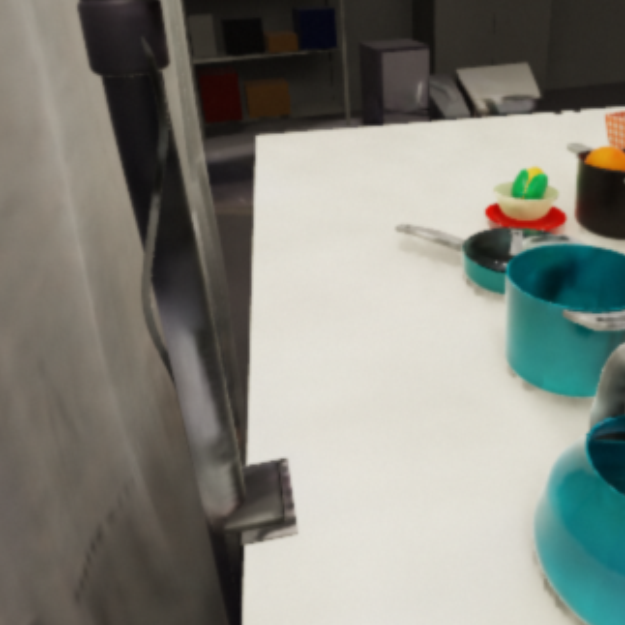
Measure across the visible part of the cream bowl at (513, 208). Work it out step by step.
Real size ≈ 6.7 cm
Edges: (497, 199), (553, 205)
Size in pixels = √((553 - 497)² + (205 - 199)²) = 56 px
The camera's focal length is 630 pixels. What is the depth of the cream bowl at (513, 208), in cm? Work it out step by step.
Depth = focal length · real size / size in pixels = 630 · 6.7 / 56 = 75.4 cm
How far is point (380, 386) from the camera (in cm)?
51.0
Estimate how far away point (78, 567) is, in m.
0.425
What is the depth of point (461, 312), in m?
0.608
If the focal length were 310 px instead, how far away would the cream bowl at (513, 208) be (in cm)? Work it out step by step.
Depth = focal length · real size / size in pixels = 310 · 6.7 / 56 = 37.1 cm
